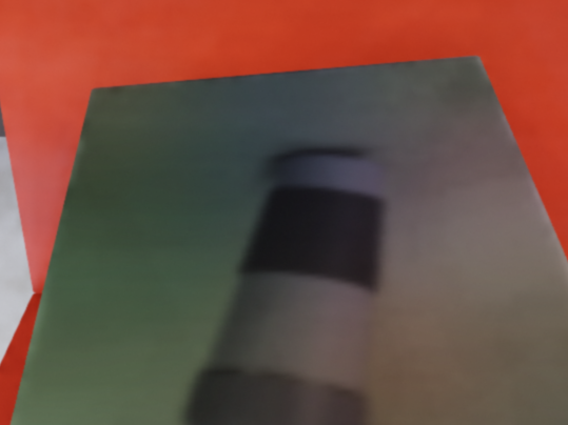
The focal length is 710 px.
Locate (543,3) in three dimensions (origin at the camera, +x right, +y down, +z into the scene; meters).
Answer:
(0.064, -0.052, 0.178)

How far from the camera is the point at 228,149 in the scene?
0.115 meters

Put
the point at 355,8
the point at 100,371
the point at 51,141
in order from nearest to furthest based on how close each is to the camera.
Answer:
1. the point at 100,371
2. the point at 355,8
3. the point at 51,141

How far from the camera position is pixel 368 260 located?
9.9 cm

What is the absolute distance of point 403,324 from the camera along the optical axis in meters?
0.091

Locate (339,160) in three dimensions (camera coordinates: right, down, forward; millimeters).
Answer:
(9, -8, 112)

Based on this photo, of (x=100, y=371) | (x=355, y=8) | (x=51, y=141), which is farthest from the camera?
(x=51, y=141)

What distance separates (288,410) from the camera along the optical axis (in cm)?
8.3

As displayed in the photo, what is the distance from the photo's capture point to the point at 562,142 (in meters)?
0.201

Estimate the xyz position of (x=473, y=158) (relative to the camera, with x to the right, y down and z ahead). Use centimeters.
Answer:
(2.8, -0.8, 10.9)

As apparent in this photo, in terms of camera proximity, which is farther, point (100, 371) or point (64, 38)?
point (64, 38)

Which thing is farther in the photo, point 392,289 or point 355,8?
point 355,8

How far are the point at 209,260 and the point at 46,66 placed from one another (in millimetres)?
111

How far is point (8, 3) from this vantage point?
0.175 meters

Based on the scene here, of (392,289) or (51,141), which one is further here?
(51,141)

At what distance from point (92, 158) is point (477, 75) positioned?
6.6 centimetres

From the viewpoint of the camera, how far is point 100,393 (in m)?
0.085

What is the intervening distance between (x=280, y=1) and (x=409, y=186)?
0.087 meters

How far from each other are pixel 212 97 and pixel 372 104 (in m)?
0.028

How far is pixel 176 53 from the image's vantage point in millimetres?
183

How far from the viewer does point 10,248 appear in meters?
0.441
